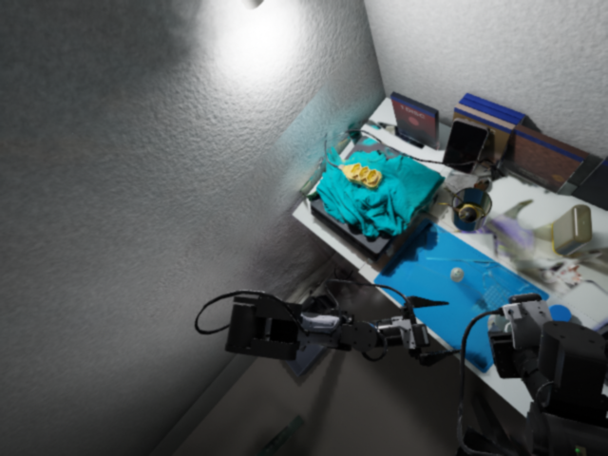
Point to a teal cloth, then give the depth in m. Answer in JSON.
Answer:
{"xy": [379, 210], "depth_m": 0.760}

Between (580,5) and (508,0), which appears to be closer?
(580,5)

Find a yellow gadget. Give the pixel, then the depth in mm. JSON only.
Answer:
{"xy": [369, 176], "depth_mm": 762}

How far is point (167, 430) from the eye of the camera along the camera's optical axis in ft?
4.844

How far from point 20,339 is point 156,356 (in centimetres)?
44.3

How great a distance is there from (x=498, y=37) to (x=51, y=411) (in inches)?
54.76

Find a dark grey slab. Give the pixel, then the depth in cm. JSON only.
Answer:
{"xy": [367, 248], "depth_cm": 78.6}

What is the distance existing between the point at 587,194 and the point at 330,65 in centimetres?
65.5

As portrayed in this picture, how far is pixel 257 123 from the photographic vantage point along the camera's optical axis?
69.6cm

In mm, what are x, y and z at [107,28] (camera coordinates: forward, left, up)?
(421, 280, 284)

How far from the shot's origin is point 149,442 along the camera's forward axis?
141.3 cm

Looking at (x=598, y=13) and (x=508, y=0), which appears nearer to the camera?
(x=598, y=13)

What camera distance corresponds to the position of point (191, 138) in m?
0.607

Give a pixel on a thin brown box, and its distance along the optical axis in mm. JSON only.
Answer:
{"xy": [496, 145], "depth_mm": 690}

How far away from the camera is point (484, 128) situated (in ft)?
2.178

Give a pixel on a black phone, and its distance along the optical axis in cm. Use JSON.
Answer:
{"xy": [466, 147], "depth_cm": 73.3}

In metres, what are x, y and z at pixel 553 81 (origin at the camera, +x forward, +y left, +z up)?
(0.519, -0.439, 0.259)

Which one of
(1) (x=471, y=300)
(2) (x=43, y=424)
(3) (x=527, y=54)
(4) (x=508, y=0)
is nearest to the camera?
(4) (x=508, y=0)

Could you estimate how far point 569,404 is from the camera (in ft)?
1.108

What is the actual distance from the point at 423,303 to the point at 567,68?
481 millimetres

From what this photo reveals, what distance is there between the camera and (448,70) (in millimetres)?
678

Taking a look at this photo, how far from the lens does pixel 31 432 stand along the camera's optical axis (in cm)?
82.5

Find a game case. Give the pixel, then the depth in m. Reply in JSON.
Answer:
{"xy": [549, 162], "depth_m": 0.631}
